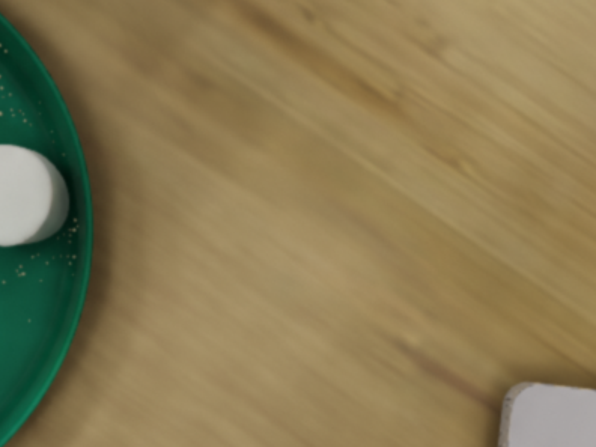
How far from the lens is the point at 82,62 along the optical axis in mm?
320

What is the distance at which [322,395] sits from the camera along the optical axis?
1.018 ft

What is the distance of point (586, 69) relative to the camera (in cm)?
32.3

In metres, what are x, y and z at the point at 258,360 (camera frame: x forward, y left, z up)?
(0.311, 0.013, -0.045)

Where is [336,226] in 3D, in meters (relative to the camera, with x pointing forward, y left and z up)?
(0.316, -0.013, -0.001)

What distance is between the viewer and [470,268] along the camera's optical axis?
31.5 cm

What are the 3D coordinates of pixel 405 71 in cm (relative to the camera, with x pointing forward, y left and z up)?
(32.2, -3.5, 5.0)

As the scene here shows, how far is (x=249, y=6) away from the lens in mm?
323

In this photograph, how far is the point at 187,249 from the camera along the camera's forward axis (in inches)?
12.38

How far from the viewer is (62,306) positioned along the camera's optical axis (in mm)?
306

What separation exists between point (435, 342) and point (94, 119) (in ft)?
0.439

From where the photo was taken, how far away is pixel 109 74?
0.320 metres

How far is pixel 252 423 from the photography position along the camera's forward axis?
309mm

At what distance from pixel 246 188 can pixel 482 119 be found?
8.1 cm
